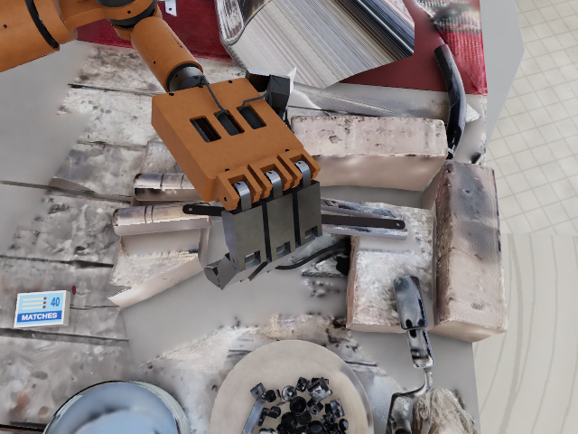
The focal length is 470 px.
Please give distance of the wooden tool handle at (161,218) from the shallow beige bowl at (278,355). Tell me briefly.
About 9.5 inches, straight-line.

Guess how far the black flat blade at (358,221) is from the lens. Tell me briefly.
Around 24.8 inches.

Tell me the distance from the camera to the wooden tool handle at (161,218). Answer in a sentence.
It's about 23.8 inches away.

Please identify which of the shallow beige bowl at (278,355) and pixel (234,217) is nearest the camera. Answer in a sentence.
Pixel (234,217) is closest.

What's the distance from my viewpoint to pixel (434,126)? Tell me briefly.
About 26.0 inches from the camera.

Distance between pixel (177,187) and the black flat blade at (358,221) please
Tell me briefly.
roughly 9.7 inches

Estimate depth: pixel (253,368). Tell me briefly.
Looks like 24.4 inches.

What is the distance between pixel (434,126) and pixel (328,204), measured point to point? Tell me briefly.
Estimated: 7.5 inches.

